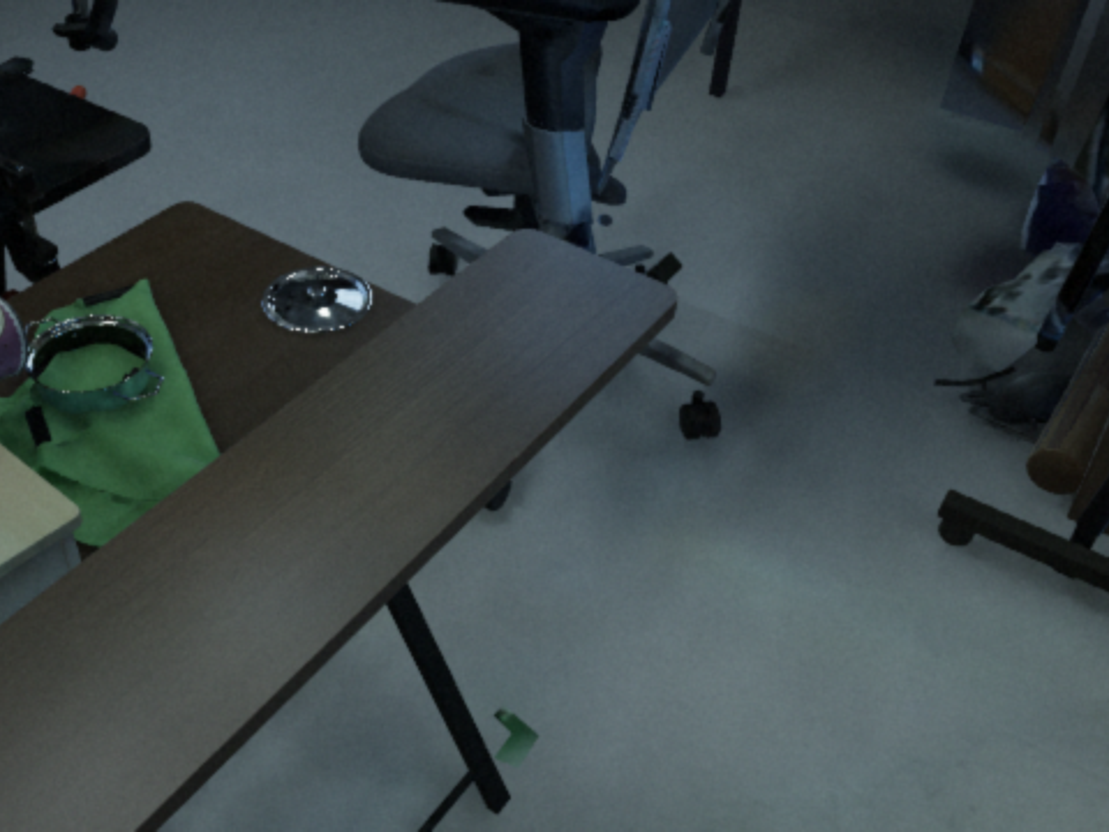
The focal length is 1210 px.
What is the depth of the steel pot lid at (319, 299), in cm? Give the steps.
Actual span: about 9.7 cm
Endpoints: (263, 299), (371, 299)
Span in the image = 371 - 263 = 108 px
Depth = focal length * actual span / span in the image = 1210 * 9.7 / 108 = 108.7 cm
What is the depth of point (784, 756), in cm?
155.4
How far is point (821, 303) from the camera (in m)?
2.301
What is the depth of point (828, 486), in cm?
192.8
